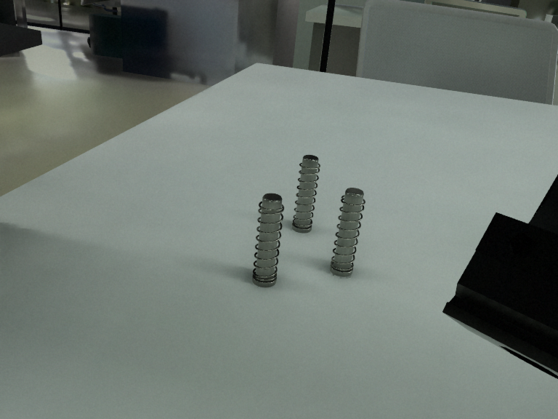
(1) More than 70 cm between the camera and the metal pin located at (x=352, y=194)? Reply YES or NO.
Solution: NO
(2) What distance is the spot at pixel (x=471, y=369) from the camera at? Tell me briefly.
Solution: Around 27.0 cm.
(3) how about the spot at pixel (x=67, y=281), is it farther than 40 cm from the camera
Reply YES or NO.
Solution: NO
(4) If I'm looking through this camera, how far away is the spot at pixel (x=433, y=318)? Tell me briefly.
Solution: Close to 30.8 cm.
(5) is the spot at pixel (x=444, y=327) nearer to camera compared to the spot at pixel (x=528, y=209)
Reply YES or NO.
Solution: YES
